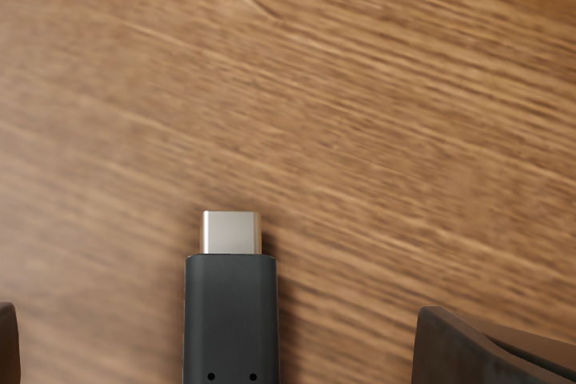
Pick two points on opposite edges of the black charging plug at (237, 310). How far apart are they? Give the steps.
Real span ~ 1.2 cm
Endpoints: (183, 310), (278, 310)
Span in pixels = 278 - 183 = 95 px
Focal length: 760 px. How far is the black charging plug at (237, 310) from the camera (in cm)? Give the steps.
Distance = focal length * real span / span in pixels = 760 * 1.2 / 95 = 9.6 cm
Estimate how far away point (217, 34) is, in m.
0.12
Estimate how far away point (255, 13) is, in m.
0.12
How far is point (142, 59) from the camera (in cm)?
11.8
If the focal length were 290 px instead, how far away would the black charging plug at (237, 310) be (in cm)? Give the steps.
Distance = focal length * real span / span in pixels = 290 * 1.2 / 95 = 3.7 cm
